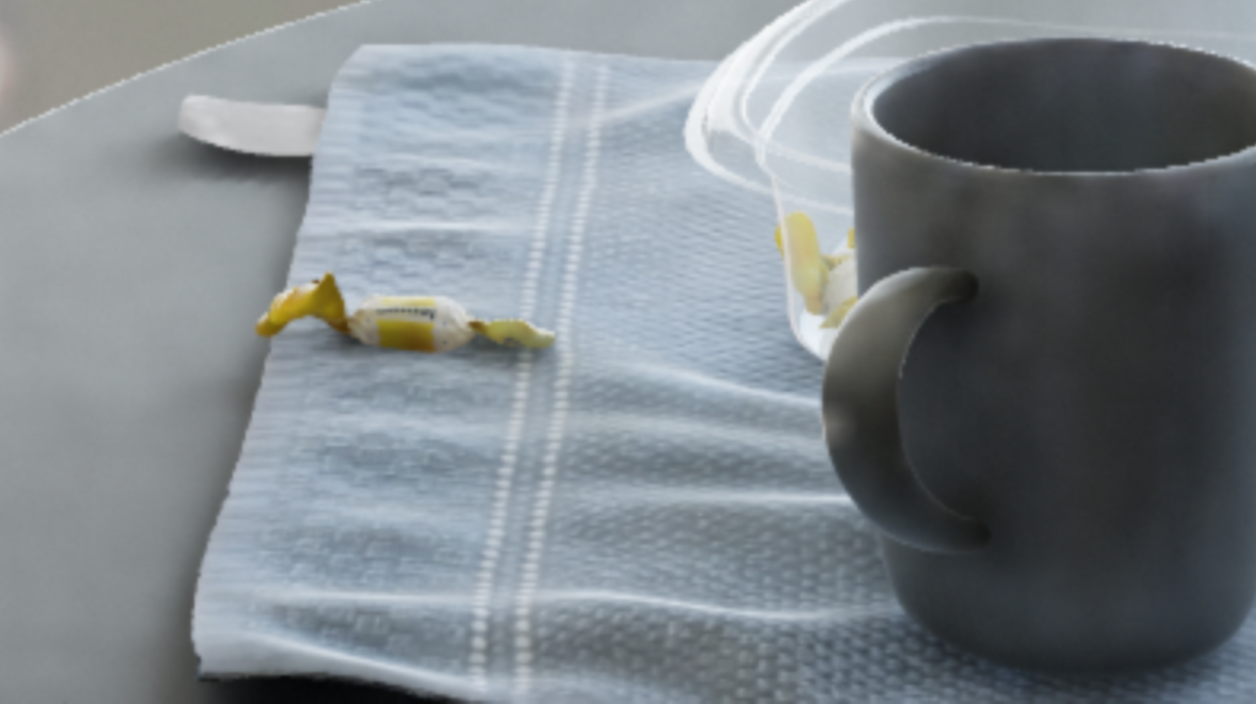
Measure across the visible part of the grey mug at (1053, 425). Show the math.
True span ≈ 13.0 cm
Endpoints: (1027, 671), (1096, 38)
Apparent span = √((1096 − 1027)² + (671 − 38)²) = 637 px
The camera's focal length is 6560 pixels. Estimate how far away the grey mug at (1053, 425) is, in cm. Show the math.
Distance = focal length × true span ÷ apparent span = 6560 × 13.0 ÷ 637 = 133.9 cm
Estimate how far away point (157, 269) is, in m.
1.49
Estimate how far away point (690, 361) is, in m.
1.43
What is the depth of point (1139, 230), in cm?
123.0
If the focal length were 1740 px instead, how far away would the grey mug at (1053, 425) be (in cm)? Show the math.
Distance = focal length × true span ÷ apparent span = 1740 × 13.0 ÷ 637 = 35.5 cm
